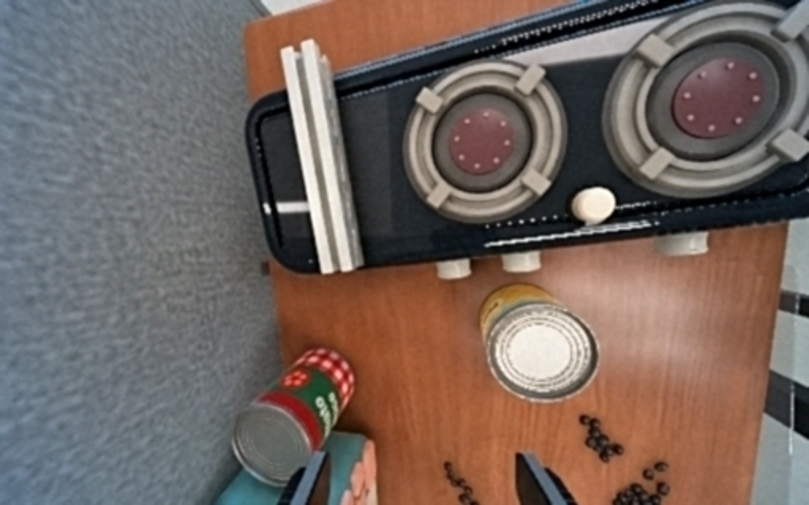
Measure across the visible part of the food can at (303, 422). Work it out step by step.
True size ≈ 6.1 cm
Edges: (270, 385), (323, 443)
Size in the image = √((323 - 270)² + (443 - 385)²) = 79 px
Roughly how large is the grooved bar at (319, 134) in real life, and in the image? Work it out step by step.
True size ≈ 13.3 cm
Edges: (302, 42), (345, 271)
Size in the image = √((345 - 302)² + (271 - 42)²) = 233 px
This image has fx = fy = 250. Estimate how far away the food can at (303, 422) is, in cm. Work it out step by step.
Distance from the camera = focal length · true size / size in the image = 250 · 6.1 / 79 = 19.3 cm
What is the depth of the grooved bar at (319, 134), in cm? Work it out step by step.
Distance from the camera = focal length · true size / size in the image = 250 · 13.3 / 233 = 14.3 cm
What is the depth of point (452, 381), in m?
0.237
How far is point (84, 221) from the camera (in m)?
0.130
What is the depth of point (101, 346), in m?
0.135
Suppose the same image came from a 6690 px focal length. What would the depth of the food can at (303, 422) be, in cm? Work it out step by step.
Distance from the camera = focal length · true size / size in the image = 6690 · 6.1 / 79 = 516.6 cm
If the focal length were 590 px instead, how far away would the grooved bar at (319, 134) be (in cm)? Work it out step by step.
Distance from the camera = focal length · true size / size in the image = 590 · 13.3 / 233 = 33.7 cm
